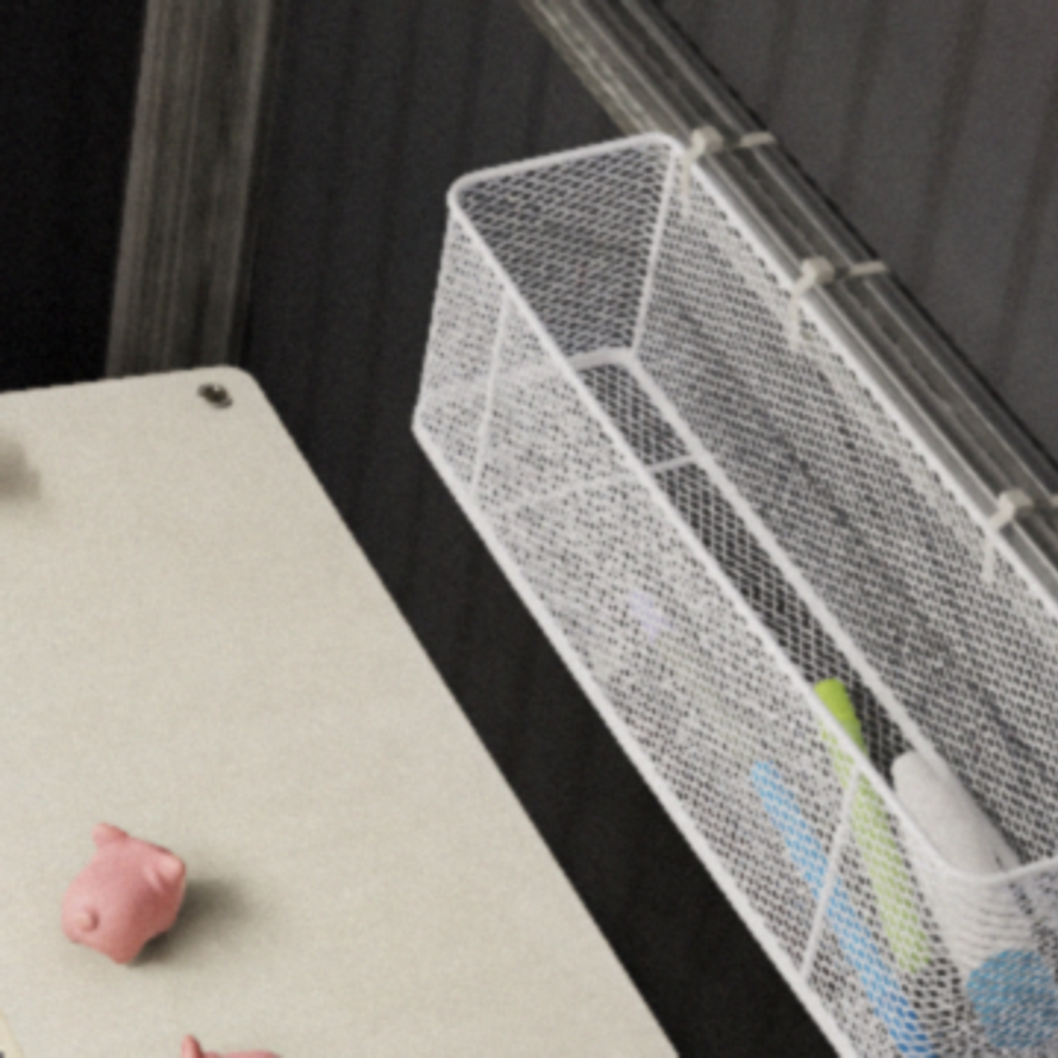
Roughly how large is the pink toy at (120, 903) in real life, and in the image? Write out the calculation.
True size ≈ 3.9 cm
Edge pixels: (100, 951), (147, 841)
Size in pixels = √((147 - 100)² + (951 - 841)²) = 120 px
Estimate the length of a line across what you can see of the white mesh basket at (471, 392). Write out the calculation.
True size ≈ 15.0 cm
Edge pixels: (626, 750), (957, 479)
Size in pixels = √((957 - 626)² + (750 - 479)²) = 428 px
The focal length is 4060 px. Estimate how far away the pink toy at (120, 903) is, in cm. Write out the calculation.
Depth = focal length · true size / size in pixels = 4060 · 3.9 / 120 = 131.9 cm
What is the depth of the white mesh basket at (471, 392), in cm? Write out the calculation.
Depth = focal length · true size / size in pixels = 4060 · 15.0 / 428 = 142.3 cm
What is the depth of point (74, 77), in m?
1.920
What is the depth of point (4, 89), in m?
1.901
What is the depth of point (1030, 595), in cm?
134.4
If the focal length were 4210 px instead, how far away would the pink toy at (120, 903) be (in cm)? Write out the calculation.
Depth = focal length · true size / size in pixels = 4210 · 3.9 / 120 = 136.8 cm
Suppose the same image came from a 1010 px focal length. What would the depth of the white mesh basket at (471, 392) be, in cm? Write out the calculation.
Depth = focal length · true size / size in pixels = 1010 · 15.0 / 428 = 35.4 cm
